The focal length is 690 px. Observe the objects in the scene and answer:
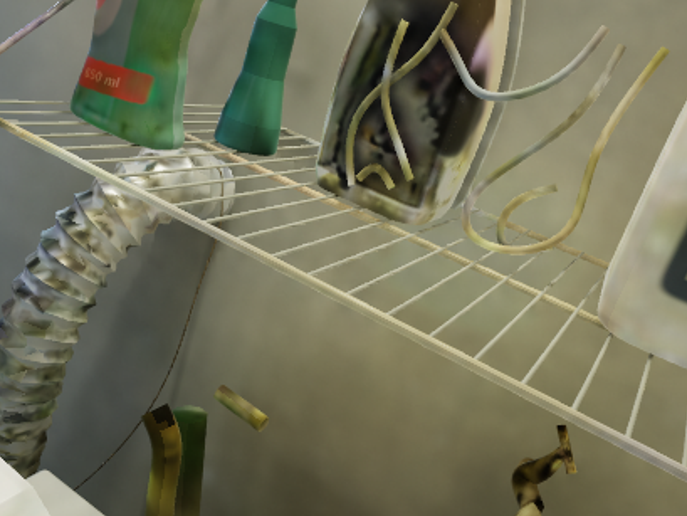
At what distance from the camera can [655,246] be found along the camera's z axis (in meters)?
0.41

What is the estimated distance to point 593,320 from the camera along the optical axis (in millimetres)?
471

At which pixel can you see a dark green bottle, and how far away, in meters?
(247, 123), 0.581 meters

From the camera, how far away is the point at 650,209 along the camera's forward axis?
16.44 inches

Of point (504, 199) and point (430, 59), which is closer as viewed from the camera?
point (430, 59)

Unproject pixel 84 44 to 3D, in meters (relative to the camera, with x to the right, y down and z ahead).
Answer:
(-0.333, -0.274, 0.873)

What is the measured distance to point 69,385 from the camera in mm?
1003

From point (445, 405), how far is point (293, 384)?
18.8cm

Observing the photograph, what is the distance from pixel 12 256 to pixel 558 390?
2.591ft

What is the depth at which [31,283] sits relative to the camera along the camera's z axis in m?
0.67

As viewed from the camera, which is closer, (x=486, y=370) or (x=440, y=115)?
(x=486, y=370)

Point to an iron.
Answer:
(415, 163)

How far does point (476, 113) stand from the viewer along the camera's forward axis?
0.51 meters

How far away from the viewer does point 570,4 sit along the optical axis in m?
0.60

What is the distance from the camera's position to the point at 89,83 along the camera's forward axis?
522mm

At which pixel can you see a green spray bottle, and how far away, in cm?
(143, 76), 50.2 cm

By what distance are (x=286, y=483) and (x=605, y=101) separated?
0.56 metres

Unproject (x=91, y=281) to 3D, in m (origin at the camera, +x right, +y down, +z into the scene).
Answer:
(-0.252, 0.023, 0.685)

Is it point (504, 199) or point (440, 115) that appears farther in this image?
point (504, 199)

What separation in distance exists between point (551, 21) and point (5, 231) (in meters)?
0.81
